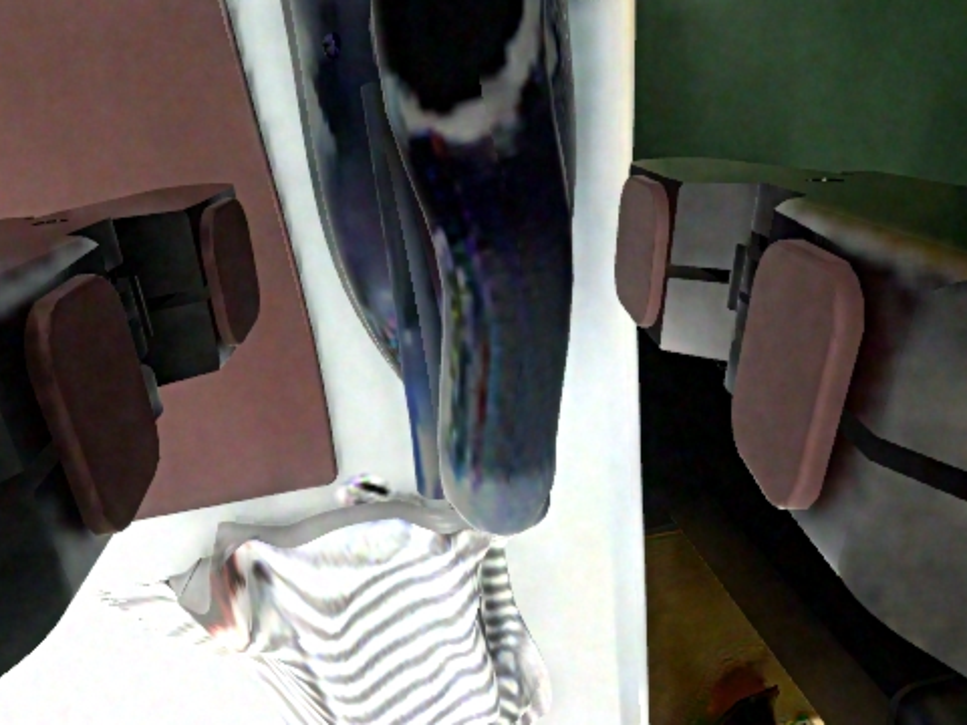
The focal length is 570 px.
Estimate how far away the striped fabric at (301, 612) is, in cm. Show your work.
Real span: about 22.1 cm
Opposite edges: (112, 612), (519, 612)
Apparent span = 519 - 112 = 407 px
Depth = focal length * real span / apparent span = 570 * 22.1 / 407 = 31.0 cm
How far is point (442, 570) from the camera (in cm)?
28.3
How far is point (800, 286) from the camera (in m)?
0.062
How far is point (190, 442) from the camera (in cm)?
26.1
